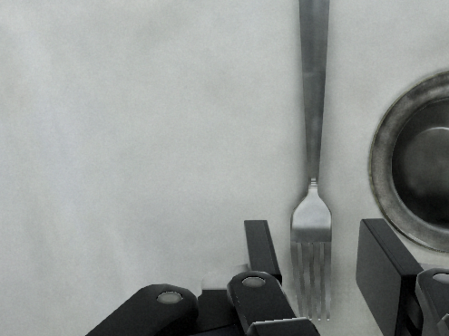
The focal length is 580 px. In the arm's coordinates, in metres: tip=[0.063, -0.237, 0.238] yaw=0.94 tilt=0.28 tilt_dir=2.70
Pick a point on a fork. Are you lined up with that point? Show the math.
Fork: pixel (312, 22)
Spot straight below the gripper: (272, 203)
Error right in the image: about 0.023 m
Error up in the image: about 0.110 m
Image right, in the arm's axes = (cos(yaw), sin(yaw)) = (cos(0.94), sin(0.94)) = (0.590, 0.808)
Image up, in the arm's axes = (-sin(yaw), cos(yaw)) = (-0.808, 0.590)
Move = error right * image right + error up * image up = 0.023 * (0.590, 0.808) + 0.110 * (-0.808, 0.590) = (-0.075, 0.083) m
Goal = tip + move = (0.063, -0.237) + (-0.075, 0.083) = (-0.012, -0.154) m
Distance to move = sqrt((-0.075)^2 + 0.083^2) = 0.112 m
Lined up (within 0.02 m)? 0.112 >= 0.02, so no
